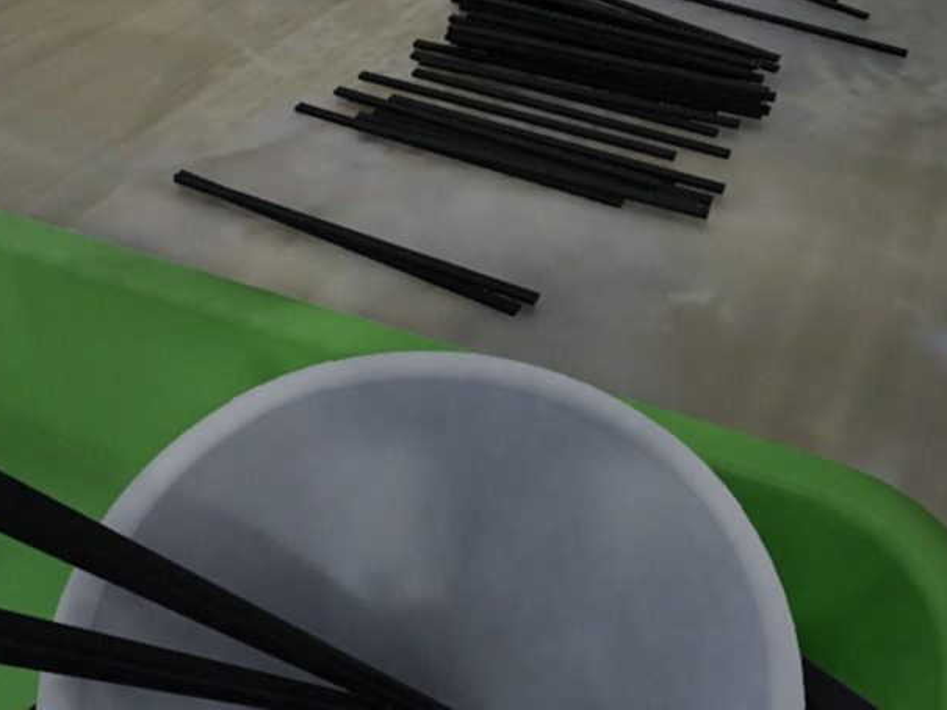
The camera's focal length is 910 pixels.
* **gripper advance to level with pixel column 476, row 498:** 20 mm.
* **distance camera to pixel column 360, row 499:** 121 mm.
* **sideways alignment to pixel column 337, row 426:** 12 mm to the left.
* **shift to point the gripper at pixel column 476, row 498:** 6 mm to the right, 12 mm up.
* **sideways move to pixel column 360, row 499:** 10 mm to the left.
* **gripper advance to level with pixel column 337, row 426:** 14 mm.
